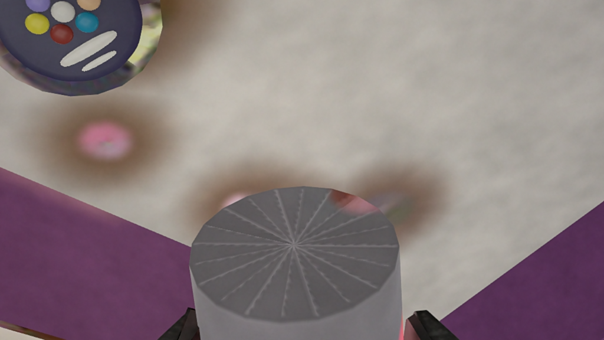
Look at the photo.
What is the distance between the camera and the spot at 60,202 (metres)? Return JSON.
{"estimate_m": 0.266}
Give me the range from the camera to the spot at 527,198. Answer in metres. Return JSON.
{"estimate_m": 0.333}
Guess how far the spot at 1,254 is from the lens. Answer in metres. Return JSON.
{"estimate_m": 0.228}
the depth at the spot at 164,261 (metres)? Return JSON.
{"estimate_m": 0.285}
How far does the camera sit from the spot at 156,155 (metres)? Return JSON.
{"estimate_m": 0.269}
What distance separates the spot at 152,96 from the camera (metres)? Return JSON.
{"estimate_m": 0.252}
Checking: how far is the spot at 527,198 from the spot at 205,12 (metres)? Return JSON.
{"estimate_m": 0.189}
